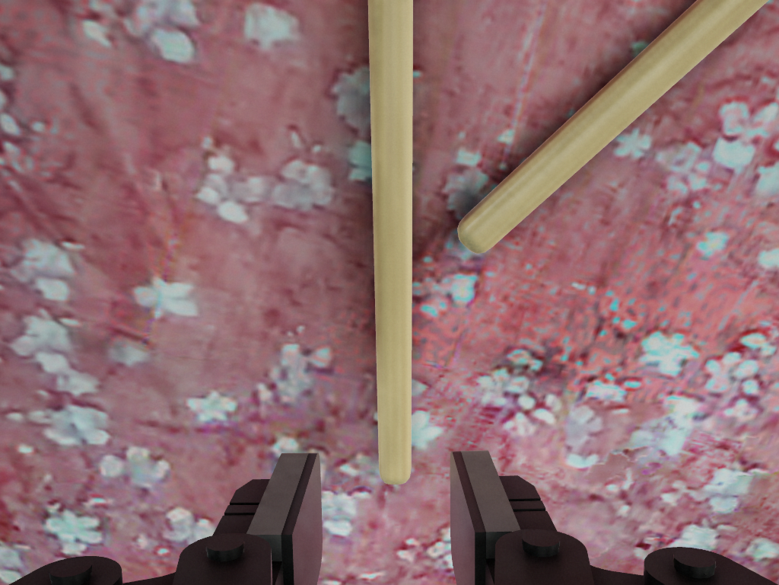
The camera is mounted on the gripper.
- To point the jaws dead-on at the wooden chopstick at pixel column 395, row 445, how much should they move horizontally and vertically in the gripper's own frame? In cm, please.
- right: 0.2 cm and up: 0.6 cm
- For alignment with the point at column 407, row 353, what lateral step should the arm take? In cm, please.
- right: 0.4 cm
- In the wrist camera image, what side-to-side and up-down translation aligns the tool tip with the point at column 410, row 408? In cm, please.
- right: 0.5 cm and up: 1.5 cm
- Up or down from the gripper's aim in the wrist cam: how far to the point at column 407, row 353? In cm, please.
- up: 2.7 cm
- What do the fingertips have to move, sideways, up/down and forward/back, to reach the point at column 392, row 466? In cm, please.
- right: 0.1 cm, up: 0.1 cm and forward: 2.2 cm
